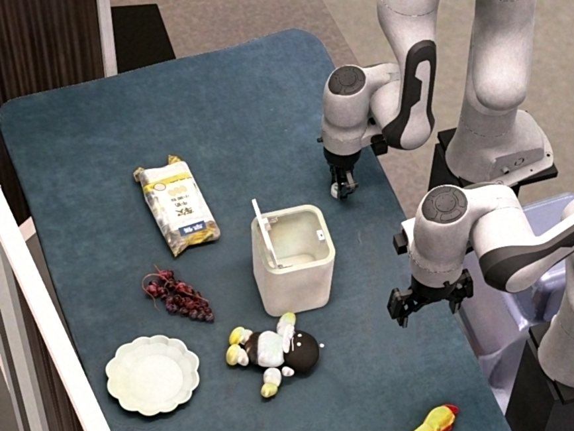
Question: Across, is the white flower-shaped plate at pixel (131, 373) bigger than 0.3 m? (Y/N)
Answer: N.

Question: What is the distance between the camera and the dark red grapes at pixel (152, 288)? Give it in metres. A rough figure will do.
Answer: Approximately 3.0 m.

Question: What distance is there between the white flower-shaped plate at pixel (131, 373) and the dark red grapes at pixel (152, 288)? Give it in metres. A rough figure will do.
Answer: Approximately 0.2 m.

